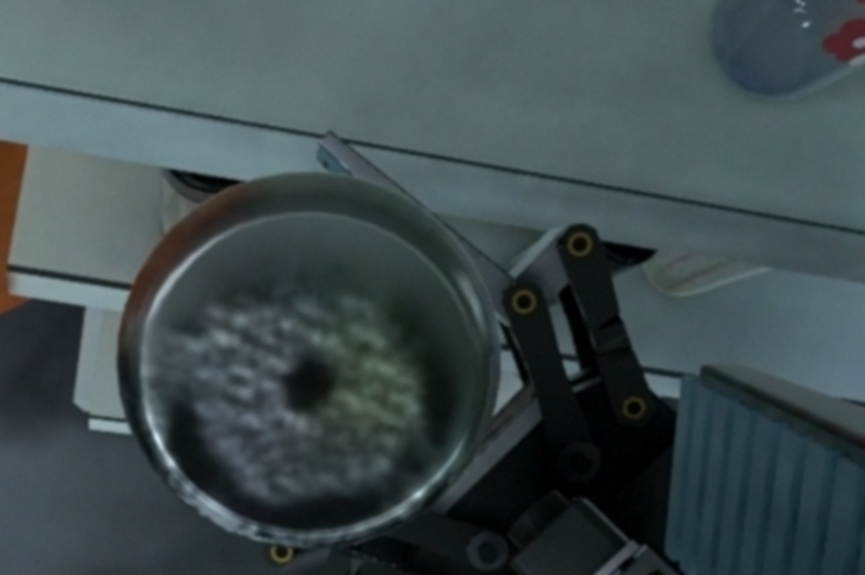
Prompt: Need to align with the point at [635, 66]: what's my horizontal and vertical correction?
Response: 158 mm right and 86 mm up

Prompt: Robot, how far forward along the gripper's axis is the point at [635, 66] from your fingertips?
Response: About 322 mm

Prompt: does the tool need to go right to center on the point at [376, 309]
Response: Yes

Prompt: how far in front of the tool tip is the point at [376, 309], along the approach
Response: About 23 mm

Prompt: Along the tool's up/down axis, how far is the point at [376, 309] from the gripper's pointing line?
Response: 14 mm up

